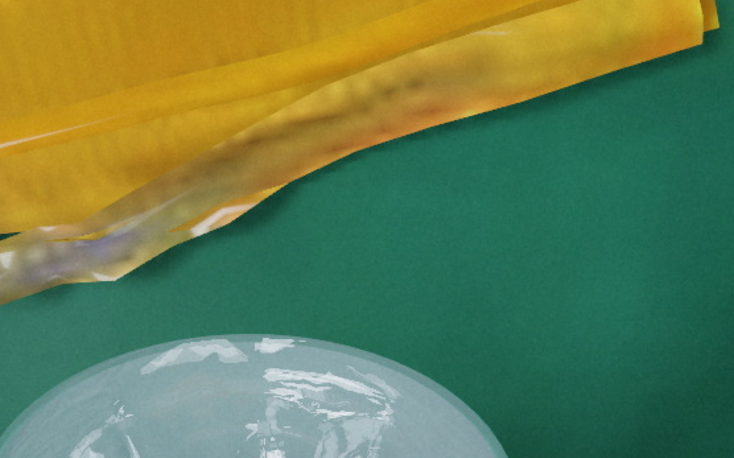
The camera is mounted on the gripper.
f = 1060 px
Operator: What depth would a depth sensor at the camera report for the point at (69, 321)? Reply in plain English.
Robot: I'd estimate 14.8 centimetres.
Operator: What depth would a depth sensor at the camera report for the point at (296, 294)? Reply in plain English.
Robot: I'd estimate 14.9 centimetres.
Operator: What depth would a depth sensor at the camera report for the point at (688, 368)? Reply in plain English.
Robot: I'd estimate 16.0 centimetres.
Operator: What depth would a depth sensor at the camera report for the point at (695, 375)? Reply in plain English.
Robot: I'd estimate 16.0 centimetres.
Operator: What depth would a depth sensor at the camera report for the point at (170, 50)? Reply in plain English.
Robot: I'd estimate 13.2 centimetres.
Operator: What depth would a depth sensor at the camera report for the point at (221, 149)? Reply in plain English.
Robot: I'd estimate 13.4 centimetres.
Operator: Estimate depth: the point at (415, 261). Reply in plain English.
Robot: I'd estimate 14.8 centimetres.
